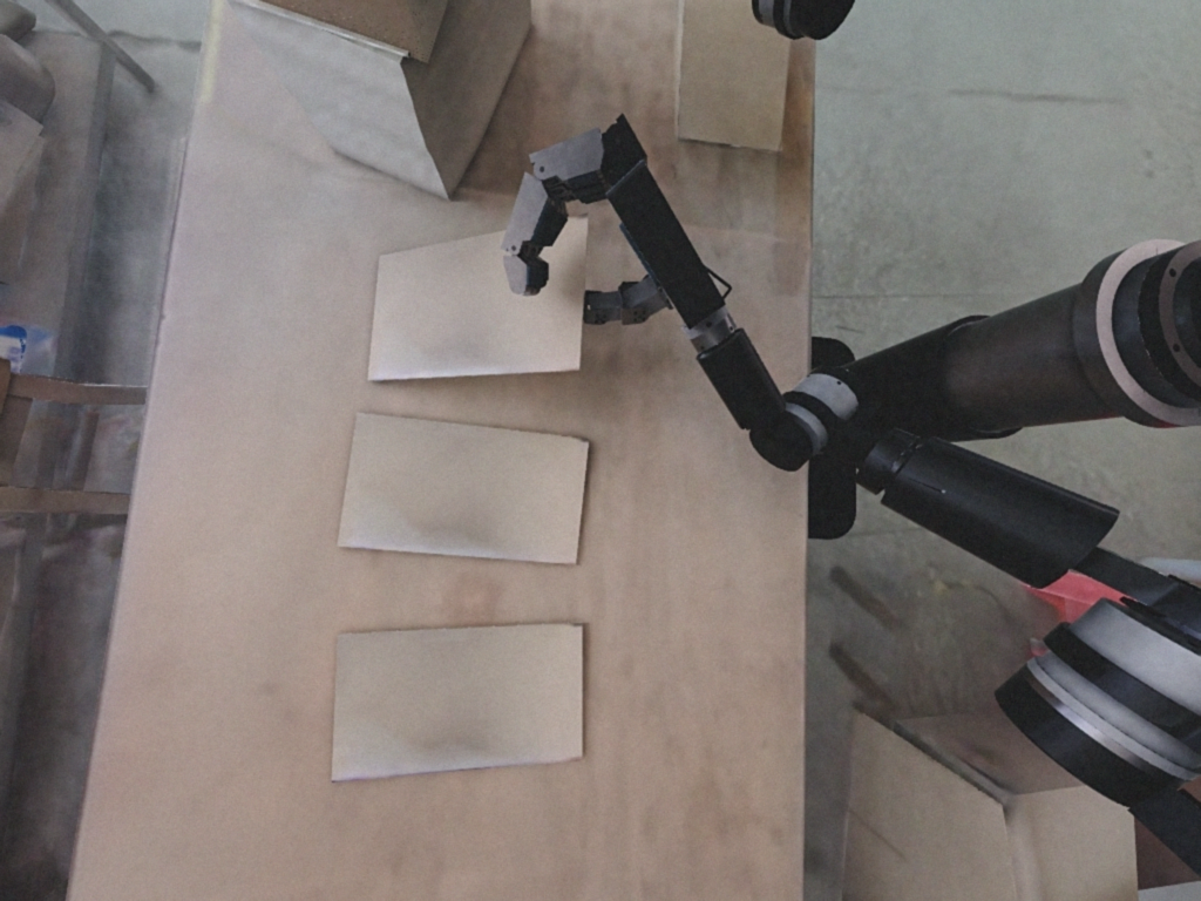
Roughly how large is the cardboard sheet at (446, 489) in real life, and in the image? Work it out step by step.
True size ≈ 31.1 cm
Opposite edges: (347, 479), (581, 504)
Apparent size = √((581 - 347)² + (504 - 479)²) = 235 px
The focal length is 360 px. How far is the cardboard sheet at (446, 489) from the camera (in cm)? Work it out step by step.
Depth = focal length · true size / apparent size = 360 · 31.1 / 235 = 47.6 cm
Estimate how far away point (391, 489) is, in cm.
47.6
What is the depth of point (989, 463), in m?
0.27
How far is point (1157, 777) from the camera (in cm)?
21.0
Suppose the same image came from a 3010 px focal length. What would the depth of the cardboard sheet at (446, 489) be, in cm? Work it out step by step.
Depth = focal length · true size / apparent size = 3010 · 31.1 / 235 = 398.3 cm
